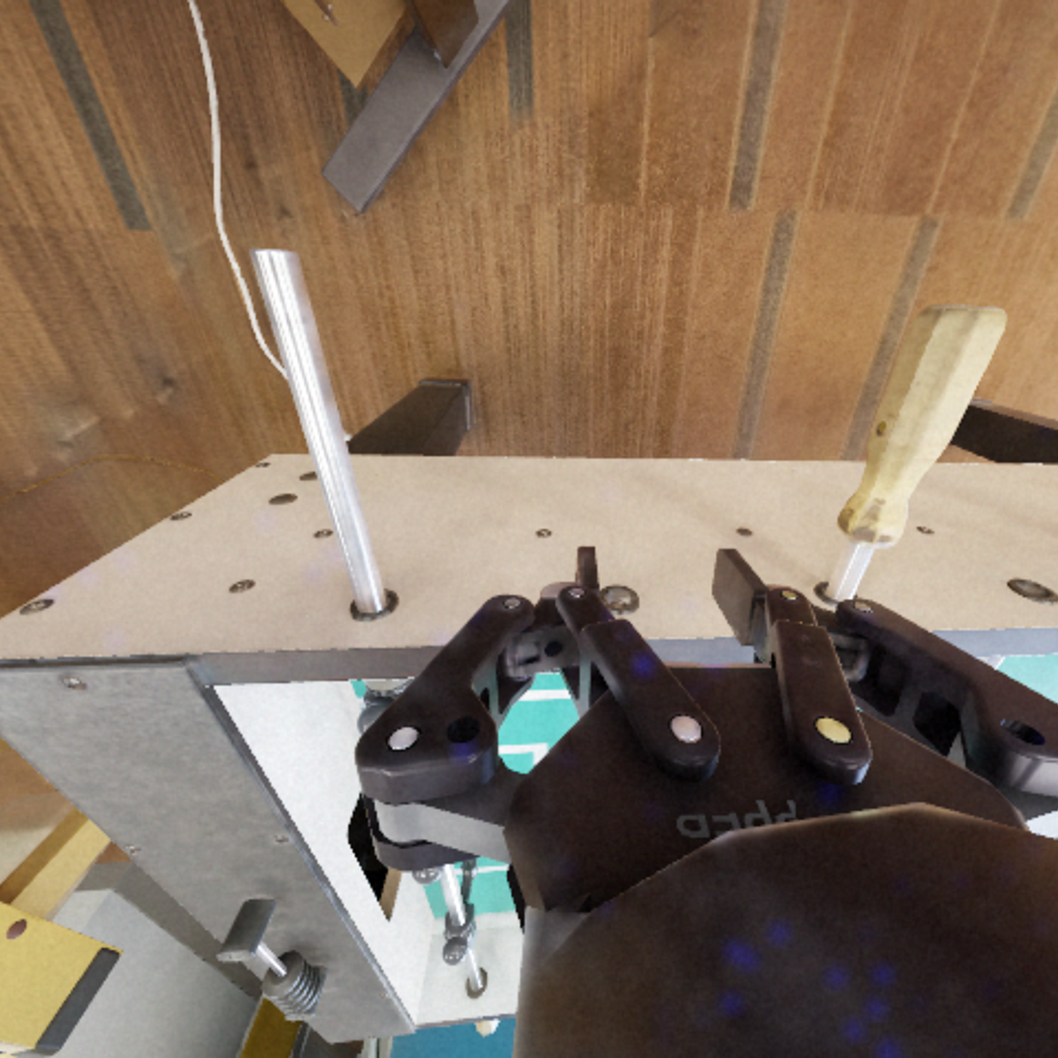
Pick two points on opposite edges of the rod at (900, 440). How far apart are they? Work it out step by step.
True span ≈ 17.0 cm
Edges: (824, 594), (968, 306)
Apparent span = √((968 − 824)² + (594 − 306)²) = 322 px
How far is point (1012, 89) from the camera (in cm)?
78.9
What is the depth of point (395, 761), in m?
0.068
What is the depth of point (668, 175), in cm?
80.8
